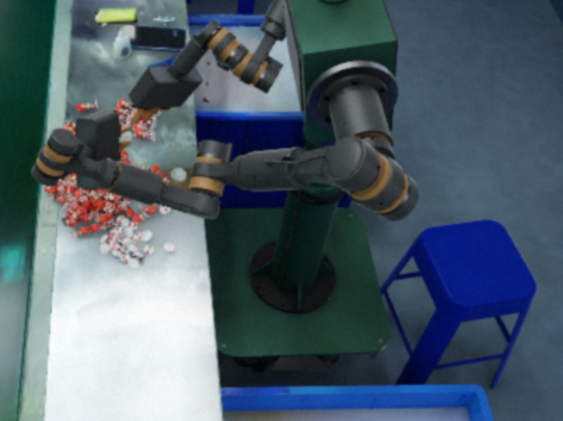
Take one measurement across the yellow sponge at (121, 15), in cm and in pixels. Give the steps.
Actual span ≈ 11.4 cm
Opposite edges: (95, 15), (136, 15)
Span in the image = 136 - 95 = 41 px
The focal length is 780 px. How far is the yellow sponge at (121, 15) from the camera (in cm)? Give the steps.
Distance from the camera = focal length · actual span / span in the image = 780 · 11.4 / 41 = 216.9 cm
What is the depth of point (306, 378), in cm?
231.5
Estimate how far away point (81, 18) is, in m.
2.141
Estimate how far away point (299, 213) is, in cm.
194.0
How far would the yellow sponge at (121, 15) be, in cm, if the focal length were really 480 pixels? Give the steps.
Distance from the camera = focal length · actual span / span in the image = 480 · 11.4 / 41 = 133.5 cm
